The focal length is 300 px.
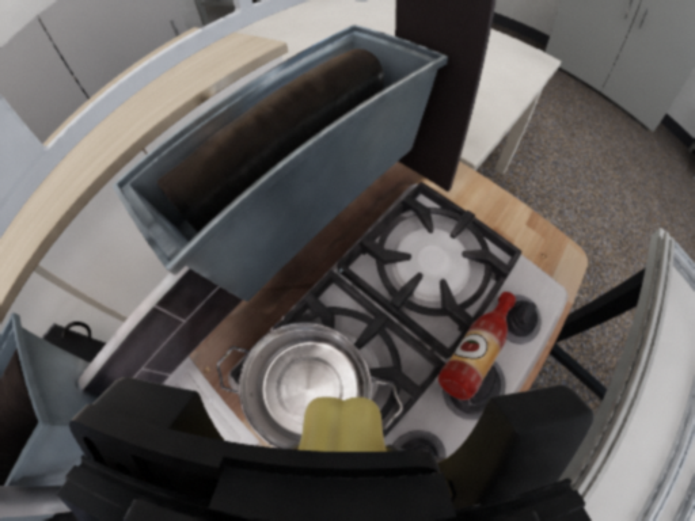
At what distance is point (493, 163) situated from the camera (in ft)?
3.386

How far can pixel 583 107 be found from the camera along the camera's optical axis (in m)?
1.215

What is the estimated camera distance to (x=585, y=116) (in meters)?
1.181

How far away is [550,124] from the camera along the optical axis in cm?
113.9

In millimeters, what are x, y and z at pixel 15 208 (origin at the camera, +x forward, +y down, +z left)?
(78, -24, 155)

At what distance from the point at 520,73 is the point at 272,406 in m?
0.773

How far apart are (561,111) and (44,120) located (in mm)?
2242

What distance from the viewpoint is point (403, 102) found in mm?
212

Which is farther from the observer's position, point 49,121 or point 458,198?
point 49,121

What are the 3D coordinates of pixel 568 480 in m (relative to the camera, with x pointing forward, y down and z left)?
(0.029, 0.035, -0.035)

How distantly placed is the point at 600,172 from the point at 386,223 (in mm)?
1368

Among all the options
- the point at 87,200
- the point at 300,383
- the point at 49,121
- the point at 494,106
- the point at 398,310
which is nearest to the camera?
the point at 300,383

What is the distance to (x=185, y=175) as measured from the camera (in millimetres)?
175

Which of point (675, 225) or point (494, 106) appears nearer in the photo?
point (494, 106)

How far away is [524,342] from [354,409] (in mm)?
195

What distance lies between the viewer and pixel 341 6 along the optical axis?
0.752m

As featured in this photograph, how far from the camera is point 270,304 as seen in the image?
0.291 metres
